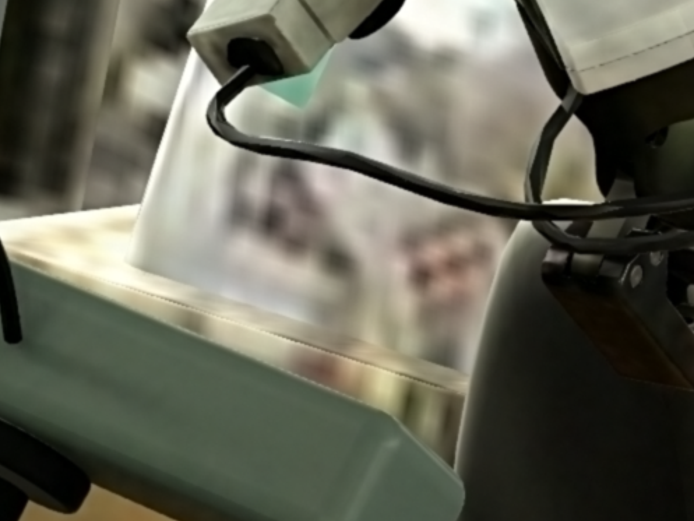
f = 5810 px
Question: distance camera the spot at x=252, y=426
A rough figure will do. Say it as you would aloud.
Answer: One hundred seven centimetres

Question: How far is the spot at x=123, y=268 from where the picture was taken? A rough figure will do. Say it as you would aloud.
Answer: Three hundred fifty-seven centimetres

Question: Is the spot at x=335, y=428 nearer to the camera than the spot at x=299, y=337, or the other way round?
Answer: The spot at x=335, y=428

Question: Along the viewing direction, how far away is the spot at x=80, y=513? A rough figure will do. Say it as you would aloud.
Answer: Three hundred fifty-three centimetres

